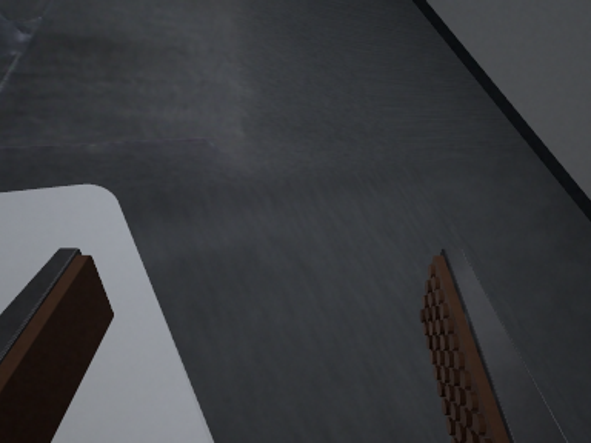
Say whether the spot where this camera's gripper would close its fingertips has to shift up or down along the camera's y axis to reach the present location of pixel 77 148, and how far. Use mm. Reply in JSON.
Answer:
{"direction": "up", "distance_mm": 254}

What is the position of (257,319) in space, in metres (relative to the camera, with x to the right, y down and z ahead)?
(-0.123, 0.322, 1.473)

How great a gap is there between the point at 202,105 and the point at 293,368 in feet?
3.828

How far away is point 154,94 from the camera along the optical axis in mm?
1848

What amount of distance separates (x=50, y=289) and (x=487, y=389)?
3.31 inches

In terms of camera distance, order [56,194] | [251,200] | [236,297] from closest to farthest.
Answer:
[56,194] → [236,297] → [251,200]

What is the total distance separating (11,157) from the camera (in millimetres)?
1415

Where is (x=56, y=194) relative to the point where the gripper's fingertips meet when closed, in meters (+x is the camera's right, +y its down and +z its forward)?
(-0.275, -0.040, 0.425)

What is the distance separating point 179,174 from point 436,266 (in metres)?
1.650

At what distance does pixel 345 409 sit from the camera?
1.427m

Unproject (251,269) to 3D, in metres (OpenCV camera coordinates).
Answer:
(-0.153, 0.170, 1.573)

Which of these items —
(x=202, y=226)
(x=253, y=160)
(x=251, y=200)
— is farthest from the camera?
(x=253, y=160)

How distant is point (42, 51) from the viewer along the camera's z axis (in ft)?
5.612

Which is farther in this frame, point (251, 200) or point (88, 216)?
point (251, 200)

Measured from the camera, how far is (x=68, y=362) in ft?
0.305

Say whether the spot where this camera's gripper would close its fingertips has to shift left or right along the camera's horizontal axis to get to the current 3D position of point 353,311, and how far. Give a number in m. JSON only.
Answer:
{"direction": "right", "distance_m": 0.226}

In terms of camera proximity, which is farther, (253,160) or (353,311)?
(253,160)

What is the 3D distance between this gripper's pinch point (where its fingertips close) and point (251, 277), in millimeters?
1457

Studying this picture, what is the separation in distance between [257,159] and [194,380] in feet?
3.160

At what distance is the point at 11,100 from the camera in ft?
5.020

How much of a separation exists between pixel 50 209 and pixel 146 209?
101.8 centimetres

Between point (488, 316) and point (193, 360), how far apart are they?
4.346 feet

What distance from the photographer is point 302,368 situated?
4.736ft

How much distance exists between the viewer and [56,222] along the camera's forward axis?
52.3 cm

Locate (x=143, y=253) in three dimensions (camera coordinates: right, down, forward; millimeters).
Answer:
(-476, 99, 1428)

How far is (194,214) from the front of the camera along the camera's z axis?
159.9 cm

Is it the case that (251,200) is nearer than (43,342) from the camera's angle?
No
